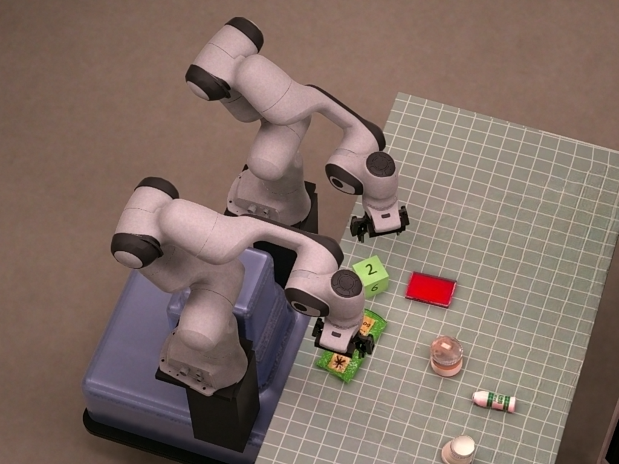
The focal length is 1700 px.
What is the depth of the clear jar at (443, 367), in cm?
433.8
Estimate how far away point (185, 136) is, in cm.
556.9
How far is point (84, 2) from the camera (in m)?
5.86
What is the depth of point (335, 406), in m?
4.27
